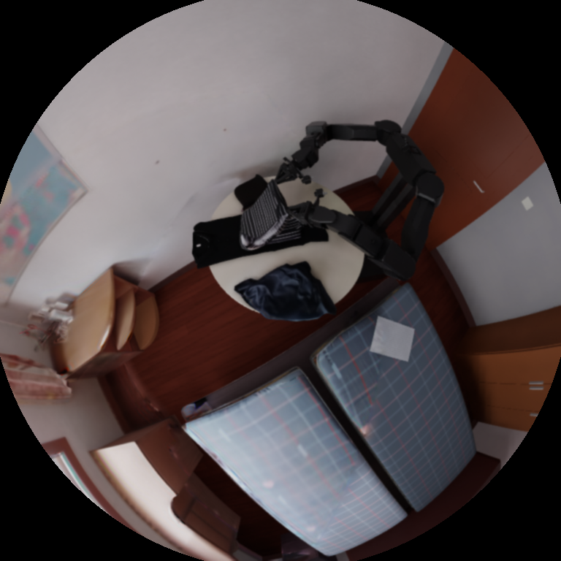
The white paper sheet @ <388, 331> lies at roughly 103.2cm from the camera.
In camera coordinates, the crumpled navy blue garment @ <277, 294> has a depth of 85.9cm.
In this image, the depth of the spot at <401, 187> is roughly 92.0cm.
